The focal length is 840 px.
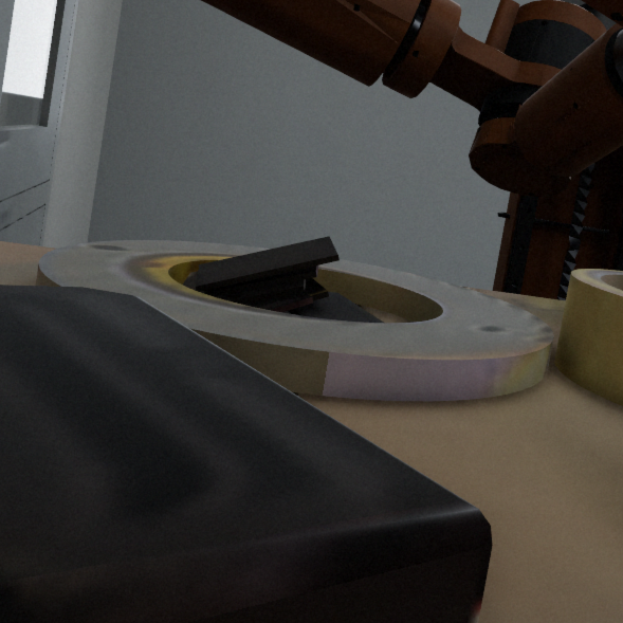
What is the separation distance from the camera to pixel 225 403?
10.7 centimetres

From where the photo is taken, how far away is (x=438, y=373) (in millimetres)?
178

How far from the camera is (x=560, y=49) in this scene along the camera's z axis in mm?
471

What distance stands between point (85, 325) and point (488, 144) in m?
0.373

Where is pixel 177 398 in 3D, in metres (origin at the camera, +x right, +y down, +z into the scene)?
(-0.016, 0.010, 0.107)

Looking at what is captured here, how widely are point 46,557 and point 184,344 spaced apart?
65 millimetres

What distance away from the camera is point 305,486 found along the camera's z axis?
0.086 m

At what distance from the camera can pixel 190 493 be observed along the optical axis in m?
0.082

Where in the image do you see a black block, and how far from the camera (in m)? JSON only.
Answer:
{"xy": [150, 519], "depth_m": 0.076}

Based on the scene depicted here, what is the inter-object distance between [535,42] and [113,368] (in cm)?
42.8

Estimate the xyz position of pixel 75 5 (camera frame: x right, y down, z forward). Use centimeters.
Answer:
(-29.5, -38.9, 109.0)

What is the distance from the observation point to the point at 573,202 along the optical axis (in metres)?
0.896

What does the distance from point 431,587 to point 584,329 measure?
0.140 metres

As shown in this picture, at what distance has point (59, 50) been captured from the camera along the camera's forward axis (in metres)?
1.036

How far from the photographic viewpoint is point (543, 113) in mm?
413
